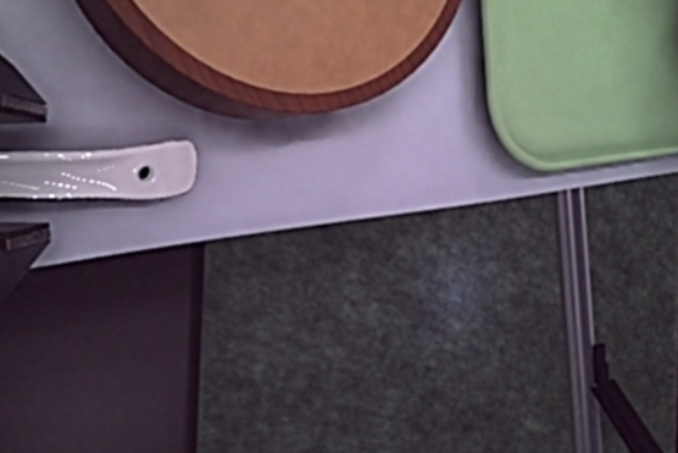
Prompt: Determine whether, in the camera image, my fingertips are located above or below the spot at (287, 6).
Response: Below

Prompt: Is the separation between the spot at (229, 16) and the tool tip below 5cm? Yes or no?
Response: No

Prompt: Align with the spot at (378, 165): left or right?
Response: Right

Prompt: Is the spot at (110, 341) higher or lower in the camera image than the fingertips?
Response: Lower

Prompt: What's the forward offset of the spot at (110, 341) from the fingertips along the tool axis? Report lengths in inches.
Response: ~15.2in

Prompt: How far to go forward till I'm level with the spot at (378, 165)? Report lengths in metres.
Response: ~0.075m

